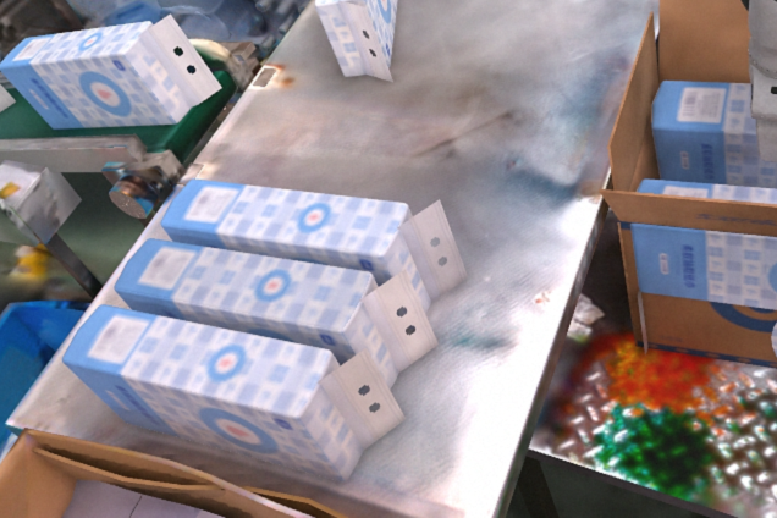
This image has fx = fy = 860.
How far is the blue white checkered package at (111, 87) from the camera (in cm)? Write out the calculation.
True size: about 18.0 cm
Endpoints: (101, 27), (118, 126)
Size in the image = sqrt((118 - 101)^2 + (126 - 27)^2) = 100 px
Depth = focal length * true size / size in the image = 860 * 18.0 / 100 = 154.8 cm
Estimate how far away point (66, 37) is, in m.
1.54
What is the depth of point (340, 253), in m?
1.05
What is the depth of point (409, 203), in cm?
129.7
